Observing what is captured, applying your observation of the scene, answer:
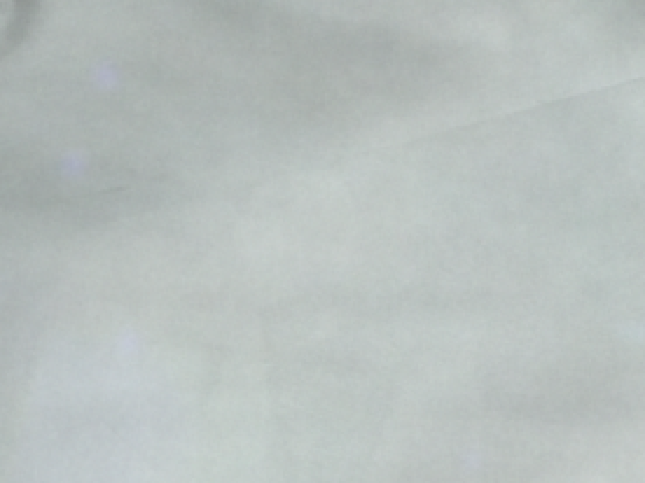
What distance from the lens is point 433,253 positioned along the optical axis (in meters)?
1.922

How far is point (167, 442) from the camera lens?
1.778 meters

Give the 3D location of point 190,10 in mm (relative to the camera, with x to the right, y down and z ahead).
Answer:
(-81, -141, 2057)

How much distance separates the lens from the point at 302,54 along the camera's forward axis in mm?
2040

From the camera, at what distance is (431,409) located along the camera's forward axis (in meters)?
1.826

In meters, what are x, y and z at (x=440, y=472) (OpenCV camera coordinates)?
(0.063, 0.123, 1.791)

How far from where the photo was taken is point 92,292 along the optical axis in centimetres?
185.6

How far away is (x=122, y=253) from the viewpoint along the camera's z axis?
74.15 inches

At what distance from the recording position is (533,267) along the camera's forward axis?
1.926 metres

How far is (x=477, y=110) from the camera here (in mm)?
2025

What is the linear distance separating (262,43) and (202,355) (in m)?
0.281

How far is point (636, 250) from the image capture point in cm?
195.0

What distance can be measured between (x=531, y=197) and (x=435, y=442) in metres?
0.220

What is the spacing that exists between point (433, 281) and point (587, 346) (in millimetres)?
95

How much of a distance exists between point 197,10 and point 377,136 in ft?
0.490

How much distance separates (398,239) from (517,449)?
17.2 cm

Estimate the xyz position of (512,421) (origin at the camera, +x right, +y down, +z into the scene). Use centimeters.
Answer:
(10.3, 9.8, 182.9)
